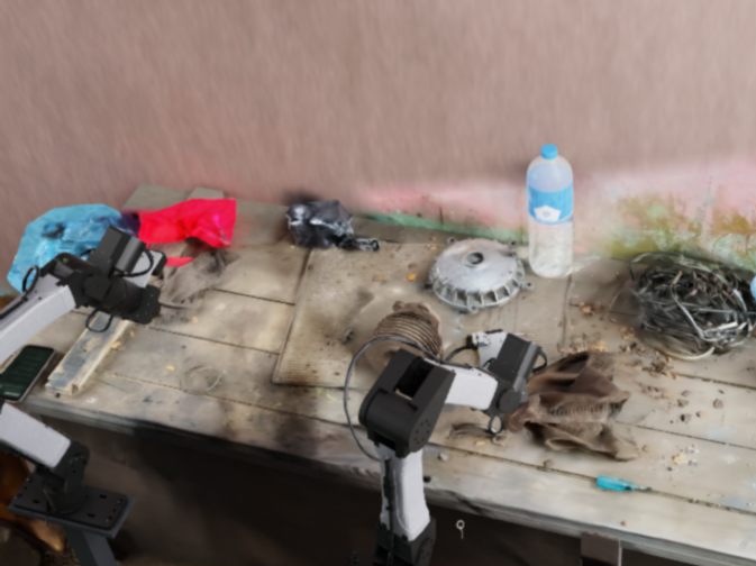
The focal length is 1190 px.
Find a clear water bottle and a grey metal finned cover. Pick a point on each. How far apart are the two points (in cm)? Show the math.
Clear water bottle: at (556, 215), depth ~ 229.2 cm
Grey metal finned cover: at (447, 266), depth ~ 239.9 cm
Offset across the image ~ 23.4 cm
Depth offset = 239.9 - 229.2 = 10.7 cm
Distance = sqrt(offset across the image**2 + depth offset**2) = sqrt(23.4**2 + 10.7**2) = 25.7 cm
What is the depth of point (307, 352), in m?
2.309
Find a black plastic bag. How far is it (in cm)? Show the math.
Location: (316, 233)
Opposite edges: (332, 246), (334, 200)
Apparent span = sqrt((334 - 332)**2 + (246 - 200)**2) = 46 px
Actual span ~ 10.2 cm
Distance from the camera = focal length * actual span / apparent span = 1190 * 10.2 / 46 = 263.9 cm
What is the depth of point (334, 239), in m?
2.520
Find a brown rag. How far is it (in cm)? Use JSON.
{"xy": [552, 414], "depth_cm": 212.2}
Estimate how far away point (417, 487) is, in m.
1.761
